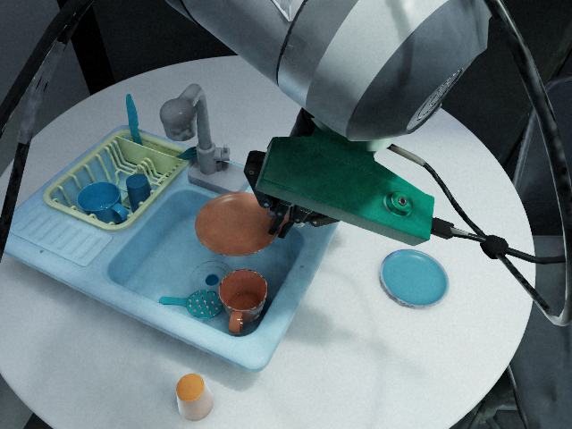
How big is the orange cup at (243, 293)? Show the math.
Actual span ≈ 6.5 cm
Edge pixels: (237, 270), (252, 321)
Apparent span = sqrt((252 - 237)^2 + (321 - 270)^2) = 53 px
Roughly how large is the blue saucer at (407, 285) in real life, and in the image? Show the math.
Actual span ≈ 9.9 cm
Edge pixels: (382, 262), (446, 294)
Apparent span = sqrt((446 - 382)^2 + (294 - 262)^2) = 72 px
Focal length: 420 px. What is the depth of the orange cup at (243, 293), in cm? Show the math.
Depth = focal length * actual span / apparent span = 420 * 6.5 / 53 = 51.5 cm
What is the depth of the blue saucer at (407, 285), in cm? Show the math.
Depth = focal length * actual span / apparent span = 420 * 9.9 / 72 = 57.8 cm
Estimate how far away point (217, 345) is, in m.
0.439
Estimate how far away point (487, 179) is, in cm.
77.2
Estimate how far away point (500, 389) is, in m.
1.215
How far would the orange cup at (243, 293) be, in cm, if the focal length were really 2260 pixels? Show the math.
Depth = focal length * actual span / apparent span = 2260 * 6.5 / 53 = 277.2 cm
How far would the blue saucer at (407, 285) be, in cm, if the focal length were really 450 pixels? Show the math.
Depth = focal length * actual span / apparent span = 450 * 9.9 / 72 = 61.9 cm
